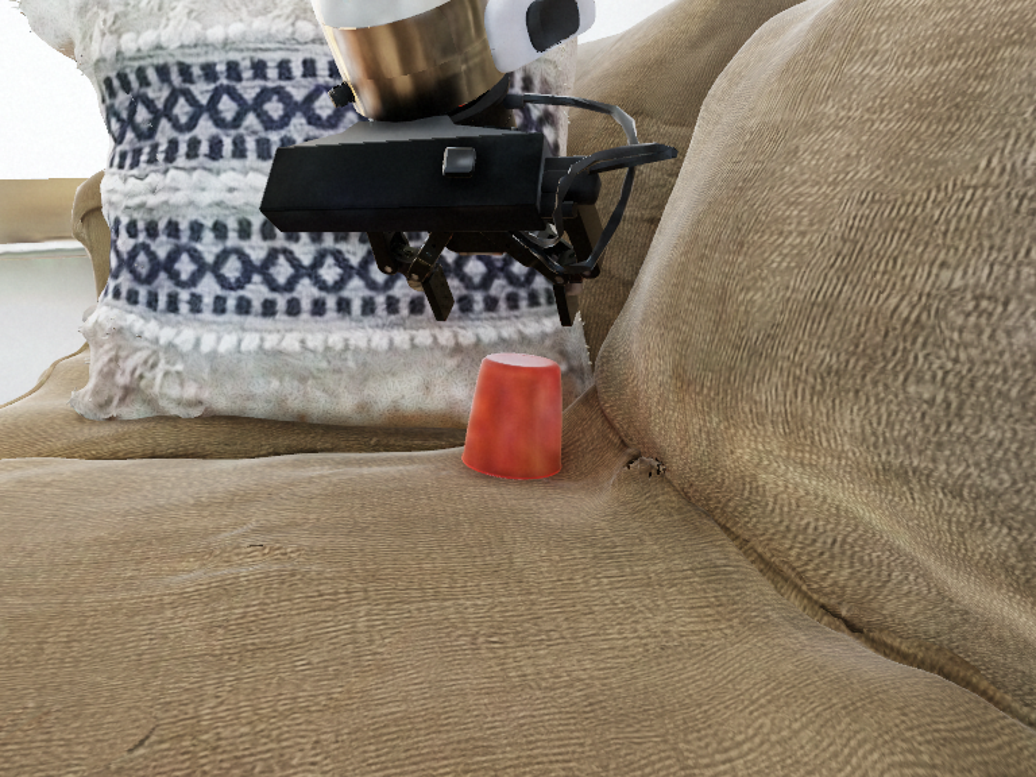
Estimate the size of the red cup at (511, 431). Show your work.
Actual size ≈ 9.7 cm
Edge pixels: (510, 478), (514, 353)
Size in pixels = √((514 - 510)² + (478 - 353)²) = 125 px
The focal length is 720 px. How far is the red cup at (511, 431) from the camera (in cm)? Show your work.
Distance from the camera = focal length × actual size / size in pixels = 720 × 9.7 / 125 = 55.9 cm
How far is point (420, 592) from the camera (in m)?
0.364
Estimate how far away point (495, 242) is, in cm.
43.3
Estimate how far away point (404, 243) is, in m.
0.493
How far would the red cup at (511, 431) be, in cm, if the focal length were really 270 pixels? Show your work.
Distance from the camera = focal length × actual size / size in pixels = 270 × 9.7 / 125 = 21.0 cm
